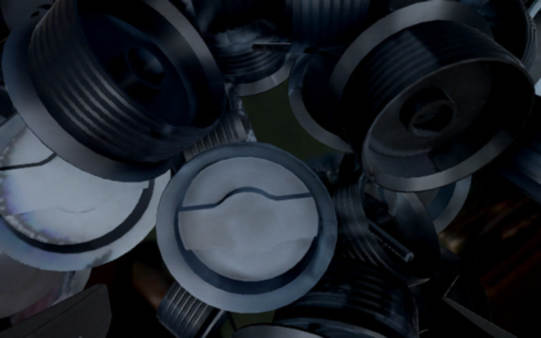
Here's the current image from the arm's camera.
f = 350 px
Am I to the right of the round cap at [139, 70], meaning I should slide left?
Yes
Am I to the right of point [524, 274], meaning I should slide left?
No
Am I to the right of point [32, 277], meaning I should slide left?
Yes
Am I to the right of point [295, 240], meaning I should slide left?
No
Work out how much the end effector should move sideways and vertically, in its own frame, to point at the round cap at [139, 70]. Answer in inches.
Aligning the claw with the round cap at [139, 70] in the tool frame takes 2.1 inches to the left and 2.5 inches up.
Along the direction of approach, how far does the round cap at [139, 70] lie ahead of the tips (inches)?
To be level with the round cap at [139, 70], the gripper must still advance 2.5 inches.
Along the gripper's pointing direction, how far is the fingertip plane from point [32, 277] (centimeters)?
Along the tool axis, point [32, 277] sits beyond the tool tip by 6.3 centimeters.
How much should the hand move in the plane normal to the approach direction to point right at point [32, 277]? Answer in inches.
To center point [32, 277] on the tool axis, the gripper moves 4.9 inches to the left and 1.6 inches down.
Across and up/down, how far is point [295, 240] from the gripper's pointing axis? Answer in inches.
The alignment correction needed for point [295, 240] in the gripper frame is 0.4 inches to the right and 0.5 inches down.
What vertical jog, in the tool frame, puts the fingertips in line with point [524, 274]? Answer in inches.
The gripper's vertical error to point [524, 274], expressed in its own frame, is 3.0 inches down.
